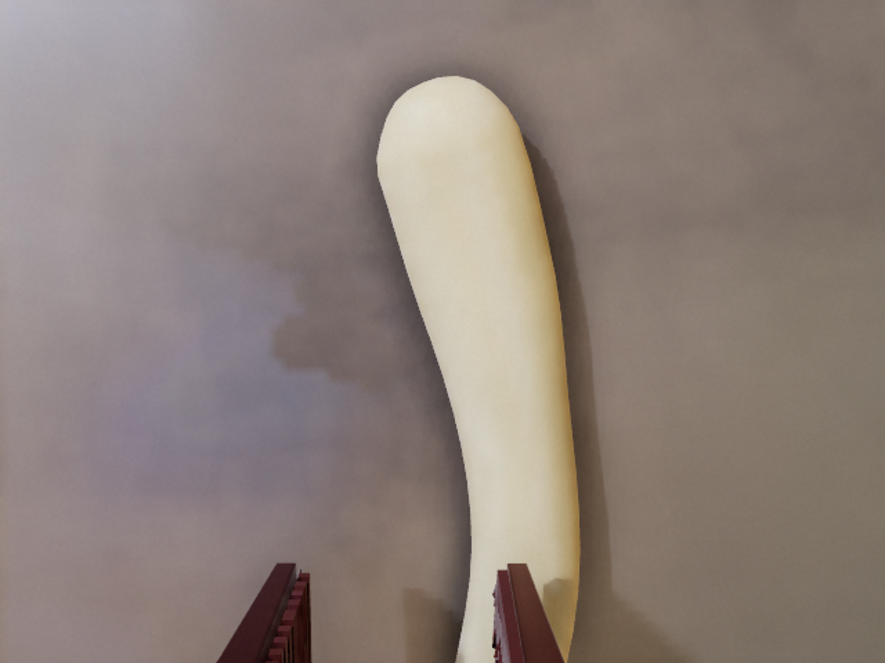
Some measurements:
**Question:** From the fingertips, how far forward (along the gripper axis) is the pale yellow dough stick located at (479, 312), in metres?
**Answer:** 0.02 m

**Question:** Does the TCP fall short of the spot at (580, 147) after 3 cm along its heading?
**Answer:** Yep

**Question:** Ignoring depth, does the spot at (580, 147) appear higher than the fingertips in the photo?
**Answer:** Yep

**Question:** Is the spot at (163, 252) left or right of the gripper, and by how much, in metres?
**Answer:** 0.05 m to the left

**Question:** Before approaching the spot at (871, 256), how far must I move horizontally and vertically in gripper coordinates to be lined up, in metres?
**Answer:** 0.11 m to the right, 0.07 m up

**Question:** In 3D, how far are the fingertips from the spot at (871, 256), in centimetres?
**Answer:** 14 cm

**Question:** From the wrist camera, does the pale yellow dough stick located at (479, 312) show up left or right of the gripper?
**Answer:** Right

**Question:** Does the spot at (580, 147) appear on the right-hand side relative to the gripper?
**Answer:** Yep

